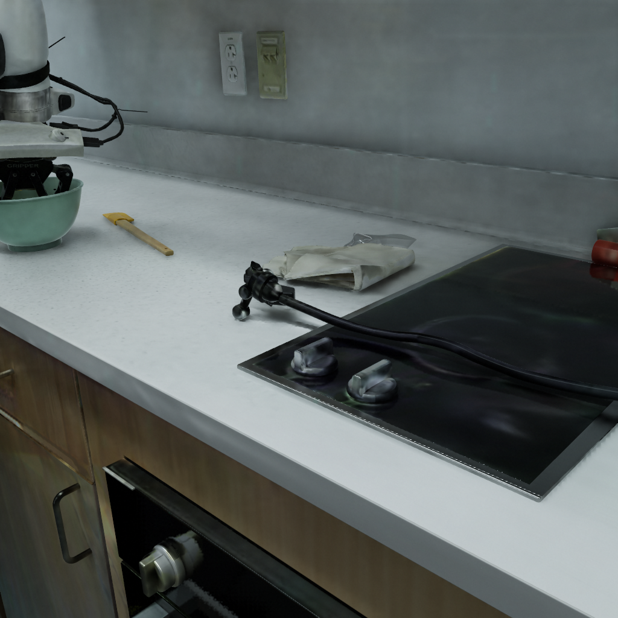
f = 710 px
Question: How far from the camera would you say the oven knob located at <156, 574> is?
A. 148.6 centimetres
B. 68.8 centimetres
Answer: B

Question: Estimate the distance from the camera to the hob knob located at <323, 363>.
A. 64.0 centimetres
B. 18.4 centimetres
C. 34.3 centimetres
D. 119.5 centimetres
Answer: A

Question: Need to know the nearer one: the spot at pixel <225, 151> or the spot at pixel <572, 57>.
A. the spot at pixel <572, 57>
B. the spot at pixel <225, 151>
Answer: A

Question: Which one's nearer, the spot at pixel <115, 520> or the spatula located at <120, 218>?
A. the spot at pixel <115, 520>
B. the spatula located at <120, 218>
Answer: A

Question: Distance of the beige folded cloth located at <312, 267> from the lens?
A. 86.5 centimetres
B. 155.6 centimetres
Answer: A

